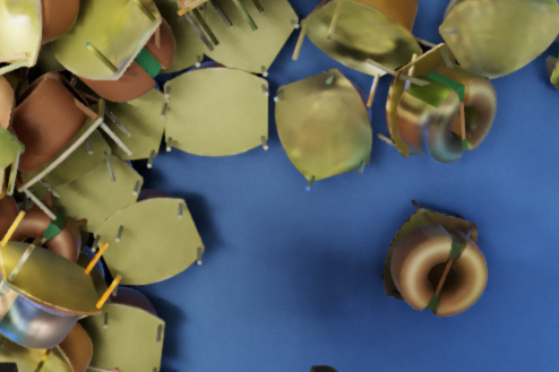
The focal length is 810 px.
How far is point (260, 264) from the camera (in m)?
0.27
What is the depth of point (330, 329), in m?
0.28
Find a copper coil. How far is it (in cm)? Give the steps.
Position in the image: (415, 267)
Endpoints: (389, 247), (487, 276)
Span in pixels = √((487 - 389)² + (276 - 247)²) = 102 px
True span ≈ 3.0 cm
Distance = focal length · true span / span in pixels = 810 · 3.0 / 102 = 23.8 cm
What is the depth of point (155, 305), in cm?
28.0
